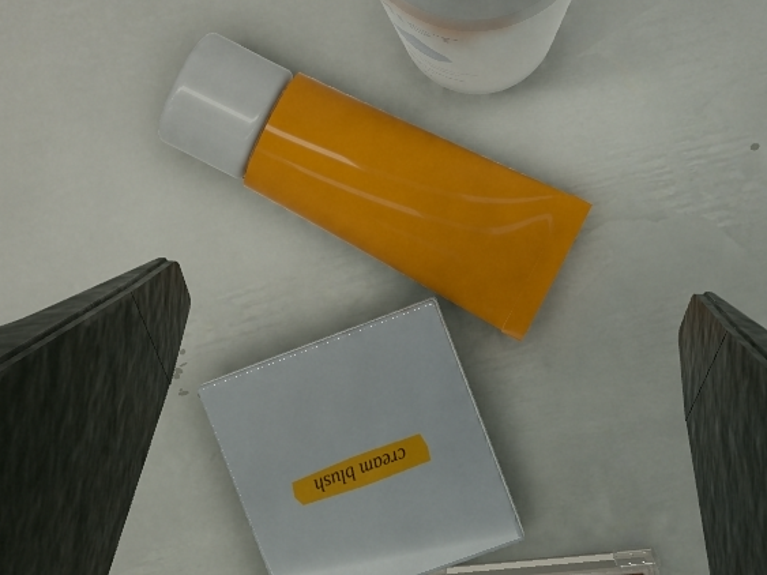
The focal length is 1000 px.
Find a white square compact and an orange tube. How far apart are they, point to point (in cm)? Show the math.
White square compact: at (368, 493), depth ≈ 27.8 cm
Orange tube: at (358, 147), depth ≈ 26.7 cm
Offset in the image plane ≈ 9.5 cm
Depth offset = 27.8 - 26.7 = 1.1 cm
Total distance = sqrt(offset in the image plane^2 + depth offset^2) = sqrt(9.5^2 + 1.1^2) = 9.6 cm
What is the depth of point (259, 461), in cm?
27.9
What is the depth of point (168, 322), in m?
0.145
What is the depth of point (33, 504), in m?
0.107
